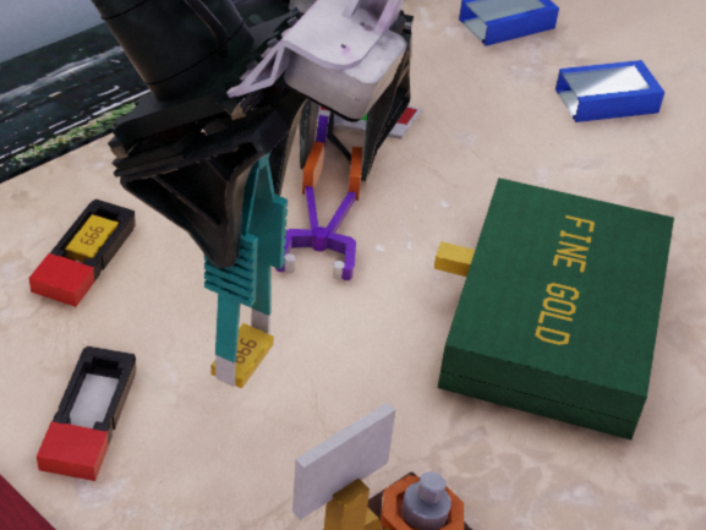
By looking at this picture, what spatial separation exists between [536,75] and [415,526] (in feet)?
1.651

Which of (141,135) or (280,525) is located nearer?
(141,135)

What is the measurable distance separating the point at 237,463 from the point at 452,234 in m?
0.259

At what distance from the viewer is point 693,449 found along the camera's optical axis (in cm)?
78.6

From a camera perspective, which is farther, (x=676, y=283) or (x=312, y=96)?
(x=676, y=283)

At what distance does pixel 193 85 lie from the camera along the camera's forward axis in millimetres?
579

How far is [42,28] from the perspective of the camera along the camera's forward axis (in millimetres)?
1062

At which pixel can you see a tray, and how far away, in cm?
(98, 406), 76.9 cm

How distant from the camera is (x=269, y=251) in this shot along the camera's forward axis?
2.279ft

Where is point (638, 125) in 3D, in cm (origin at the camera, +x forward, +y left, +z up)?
(102.3, -23.1, 11.4)

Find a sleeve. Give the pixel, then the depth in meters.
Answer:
(583, 104), 1.008 meters

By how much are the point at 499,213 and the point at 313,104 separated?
0.537 ft

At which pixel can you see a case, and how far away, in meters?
(580, 294), 0.817 meters

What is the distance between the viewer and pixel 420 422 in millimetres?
785

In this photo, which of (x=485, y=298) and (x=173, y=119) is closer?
(x=173, y=119)

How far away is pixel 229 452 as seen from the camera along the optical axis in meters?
0.757

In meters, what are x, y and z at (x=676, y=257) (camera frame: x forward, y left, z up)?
(0.912, -0.232, 0.006)

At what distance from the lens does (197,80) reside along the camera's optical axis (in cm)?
57.8

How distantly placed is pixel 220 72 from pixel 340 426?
0.282 metres

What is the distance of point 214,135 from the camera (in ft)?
1.945
